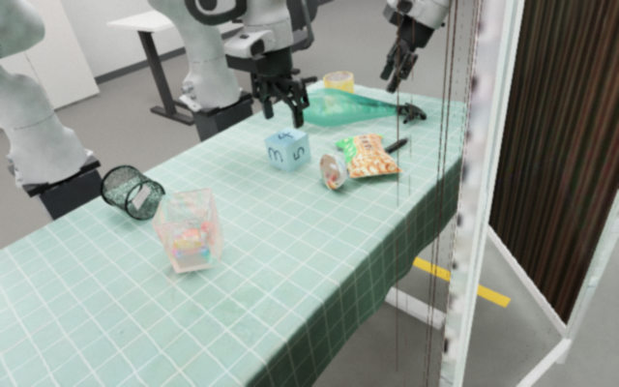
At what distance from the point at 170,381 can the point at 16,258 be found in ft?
1.518

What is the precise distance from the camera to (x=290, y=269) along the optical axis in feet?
2.087

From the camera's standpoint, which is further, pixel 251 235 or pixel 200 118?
pixel 200 118

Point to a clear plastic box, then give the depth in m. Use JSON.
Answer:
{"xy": [184, 231], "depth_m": 0.610}

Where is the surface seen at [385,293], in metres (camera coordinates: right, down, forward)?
(0.139, 0.183, 0.732)

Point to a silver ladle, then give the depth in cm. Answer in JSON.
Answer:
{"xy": [332, 163], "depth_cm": 81.3}

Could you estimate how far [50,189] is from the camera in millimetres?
961

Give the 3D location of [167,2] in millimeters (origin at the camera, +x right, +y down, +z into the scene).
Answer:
(-360, -486, 1017)

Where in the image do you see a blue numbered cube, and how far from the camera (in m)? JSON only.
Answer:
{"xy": [291, 154], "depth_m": 0.862}

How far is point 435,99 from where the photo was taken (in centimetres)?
110.2

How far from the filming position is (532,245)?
128.8cm

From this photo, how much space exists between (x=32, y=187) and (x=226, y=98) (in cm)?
56.2

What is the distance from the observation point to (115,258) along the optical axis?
2.339ft

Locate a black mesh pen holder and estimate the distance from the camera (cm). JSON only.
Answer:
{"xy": [139, 199], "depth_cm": 76.8}

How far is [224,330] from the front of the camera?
1.823 ft

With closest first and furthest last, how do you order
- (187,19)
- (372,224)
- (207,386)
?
(207,386), (372,224), (187,19)

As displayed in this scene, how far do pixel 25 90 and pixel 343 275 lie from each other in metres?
0.799

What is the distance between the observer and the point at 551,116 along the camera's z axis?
3.553ft

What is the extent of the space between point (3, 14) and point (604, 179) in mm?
1349

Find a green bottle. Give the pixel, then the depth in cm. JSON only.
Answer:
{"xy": [337, 103], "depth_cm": 97.4}

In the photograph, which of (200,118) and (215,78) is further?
(200,118)

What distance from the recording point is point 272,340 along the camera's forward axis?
1.749 ft
